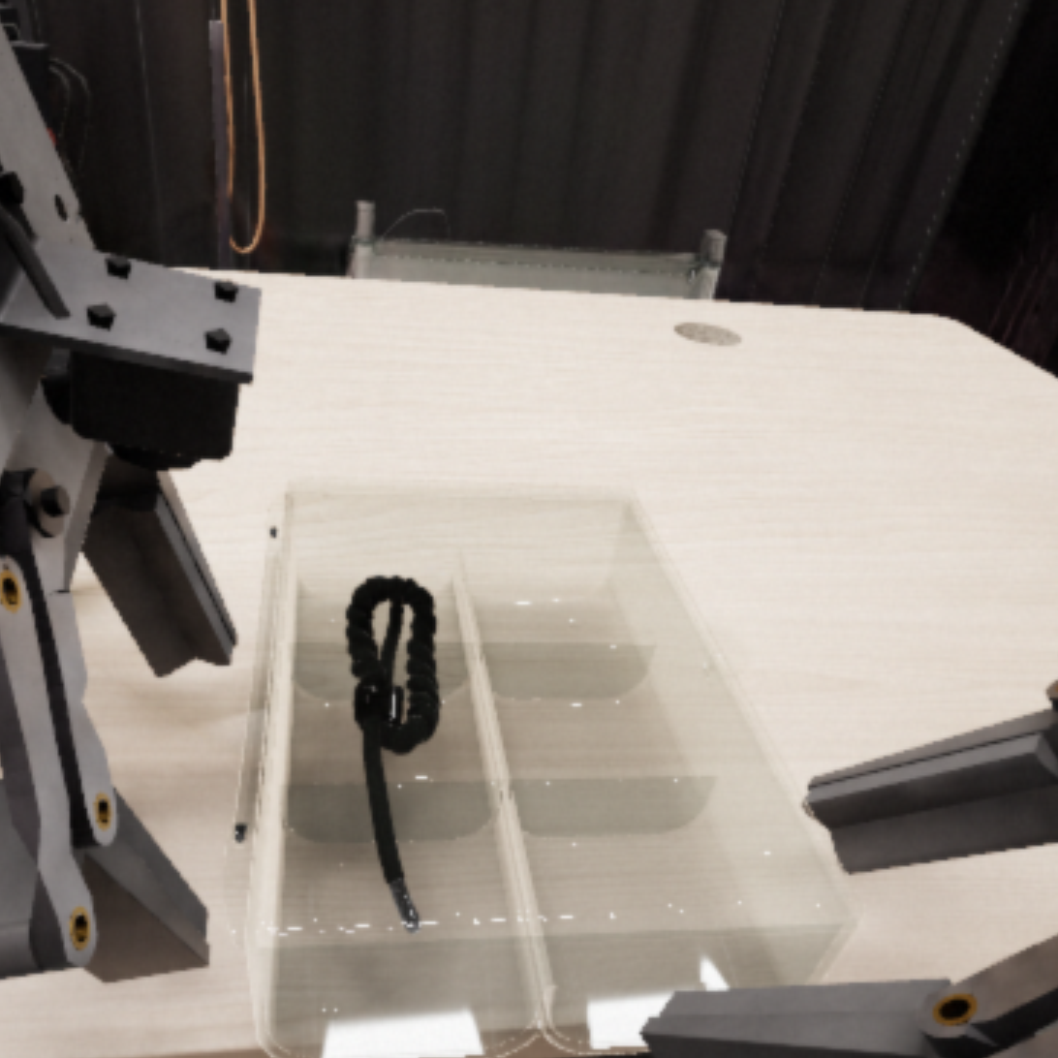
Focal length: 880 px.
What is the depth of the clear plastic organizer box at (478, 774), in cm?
20.1
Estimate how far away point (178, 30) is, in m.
1.628
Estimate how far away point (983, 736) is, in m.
0.194
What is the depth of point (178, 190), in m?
1.791
